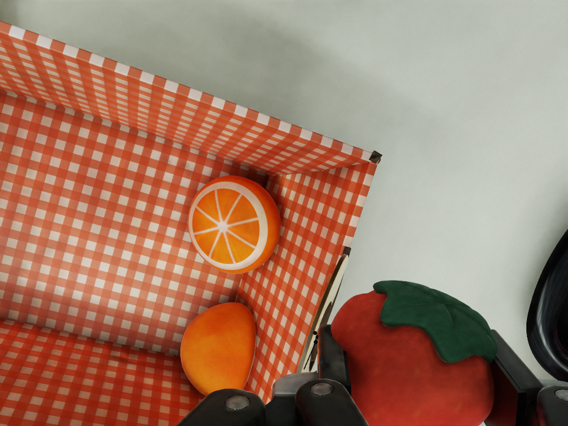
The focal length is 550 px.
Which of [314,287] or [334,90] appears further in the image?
[334,90]

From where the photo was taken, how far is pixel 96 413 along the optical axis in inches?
10.89

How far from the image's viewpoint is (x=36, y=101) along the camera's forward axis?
309 millimetres

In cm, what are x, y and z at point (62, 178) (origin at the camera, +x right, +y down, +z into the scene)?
(-12.9, -2.0, 31.8)

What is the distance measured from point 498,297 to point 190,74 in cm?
24.4

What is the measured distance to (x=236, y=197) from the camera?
0.993 feet

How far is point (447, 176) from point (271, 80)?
128 mm

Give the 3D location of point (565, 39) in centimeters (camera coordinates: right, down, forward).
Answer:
(16.8, -10.4, 32.5)

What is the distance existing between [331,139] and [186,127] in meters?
0.079

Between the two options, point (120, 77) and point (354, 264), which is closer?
point (120, 77)

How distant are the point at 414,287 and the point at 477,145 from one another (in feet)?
0.674

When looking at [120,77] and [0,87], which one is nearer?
[120,77]

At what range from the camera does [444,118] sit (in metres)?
0.339

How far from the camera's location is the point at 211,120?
0.260m

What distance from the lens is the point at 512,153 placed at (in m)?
0.334

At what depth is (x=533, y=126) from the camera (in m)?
0.331

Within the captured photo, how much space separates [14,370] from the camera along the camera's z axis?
28.5cm
